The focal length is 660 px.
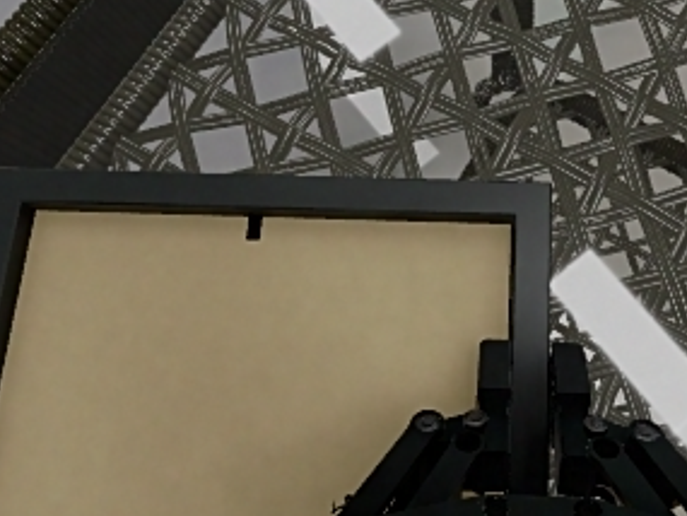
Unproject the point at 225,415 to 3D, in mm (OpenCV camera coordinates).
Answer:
(-28, 41, 182)

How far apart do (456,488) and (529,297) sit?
57mm

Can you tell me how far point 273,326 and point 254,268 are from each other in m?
0.02

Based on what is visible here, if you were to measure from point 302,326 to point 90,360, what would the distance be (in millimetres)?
57

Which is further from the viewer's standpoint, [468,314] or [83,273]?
[83,273]

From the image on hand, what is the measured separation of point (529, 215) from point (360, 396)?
0.212ft

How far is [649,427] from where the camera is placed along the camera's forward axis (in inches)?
5.12

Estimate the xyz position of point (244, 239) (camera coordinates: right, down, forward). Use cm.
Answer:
(-2.5, -0.5, 19.1)

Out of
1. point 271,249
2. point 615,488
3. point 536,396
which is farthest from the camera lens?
point 271,249

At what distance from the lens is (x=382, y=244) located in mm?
182

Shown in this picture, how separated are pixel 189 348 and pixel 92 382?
0.03 metres

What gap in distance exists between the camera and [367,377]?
17.5cm

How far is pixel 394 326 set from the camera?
0.18 metres

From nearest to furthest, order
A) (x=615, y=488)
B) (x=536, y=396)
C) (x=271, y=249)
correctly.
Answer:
(x=615, y=488)
(x=536, y=396)
(x=271, y=249)

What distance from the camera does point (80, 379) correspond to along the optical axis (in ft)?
0.63

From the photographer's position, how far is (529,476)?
155mm

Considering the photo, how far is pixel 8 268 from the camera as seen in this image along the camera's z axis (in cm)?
19.9

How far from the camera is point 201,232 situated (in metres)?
0.19

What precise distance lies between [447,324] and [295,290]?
4.2 centimetres

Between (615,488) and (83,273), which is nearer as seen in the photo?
(615,488)

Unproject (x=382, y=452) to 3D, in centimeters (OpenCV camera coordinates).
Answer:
(1.1, 4.9, 17.1)

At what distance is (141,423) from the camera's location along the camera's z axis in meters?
0.19
